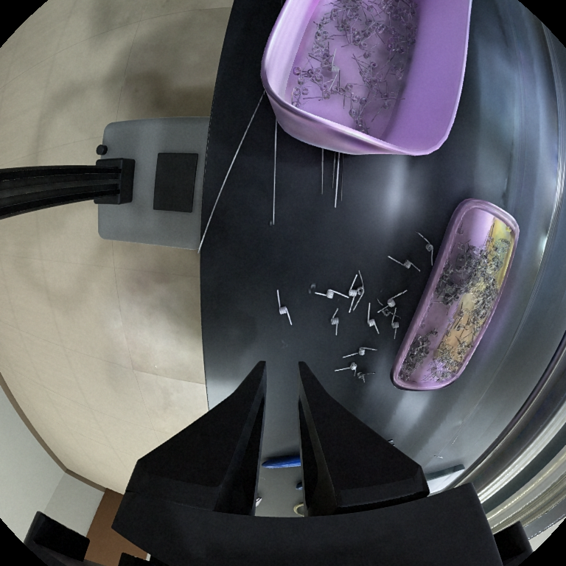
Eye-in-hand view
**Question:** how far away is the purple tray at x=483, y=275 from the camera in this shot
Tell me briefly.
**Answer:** 133 millimetres or so.

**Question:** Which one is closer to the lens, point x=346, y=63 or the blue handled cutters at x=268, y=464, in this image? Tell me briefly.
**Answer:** Point x=346, y=63.

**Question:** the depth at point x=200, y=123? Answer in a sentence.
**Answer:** It's roughly 676 millimetres from the lens.

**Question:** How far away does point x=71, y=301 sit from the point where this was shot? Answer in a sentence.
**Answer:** I'd estimate 1124 millimetres.

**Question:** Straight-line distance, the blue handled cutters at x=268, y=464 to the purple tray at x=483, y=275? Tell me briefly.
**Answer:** approx 245 millimetres

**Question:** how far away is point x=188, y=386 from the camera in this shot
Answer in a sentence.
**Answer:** I'd estimate 1311 millimetres.

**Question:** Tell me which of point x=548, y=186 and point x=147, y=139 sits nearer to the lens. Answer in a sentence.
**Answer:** Point x=548, y=186 is closest.

